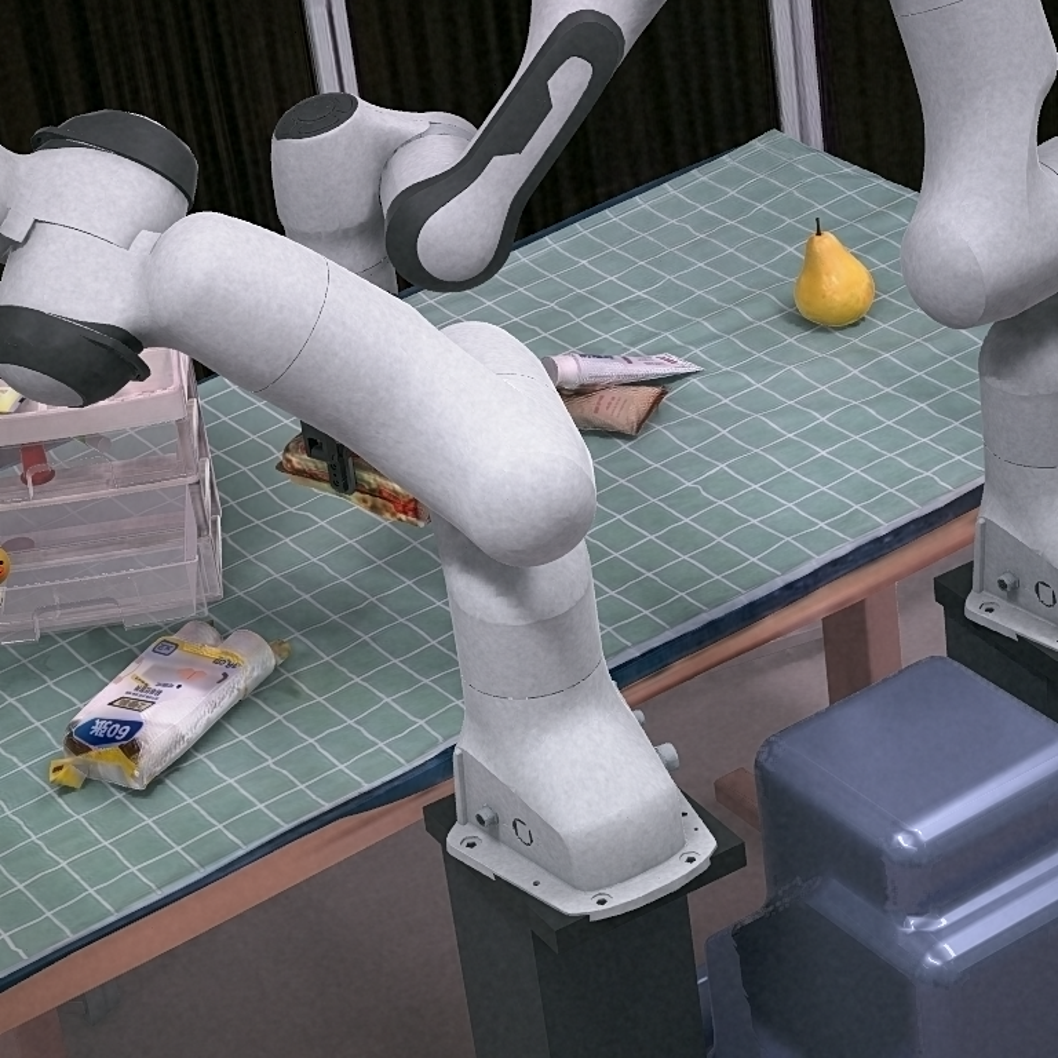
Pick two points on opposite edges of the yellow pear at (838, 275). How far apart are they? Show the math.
Actual size ≈ 7.2 cm
Endpoints: (803, 266), (874, 286)
Apparent size = sqrt((874 - 803)^2 + (286 - 266)^2) = 74 px
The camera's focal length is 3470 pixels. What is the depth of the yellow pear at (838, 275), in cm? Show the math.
Distance = focal length * actual size / apparent size = 3470 * 7.2 / 74 = 337.6 cm
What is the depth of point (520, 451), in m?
2.440
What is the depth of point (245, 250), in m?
2.401
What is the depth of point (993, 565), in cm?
286.5
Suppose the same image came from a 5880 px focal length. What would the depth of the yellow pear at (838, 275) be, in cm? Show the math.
Distance = focal length * actual size / apparent size = 5880 * 7.2 / 74 = 572.1 cm
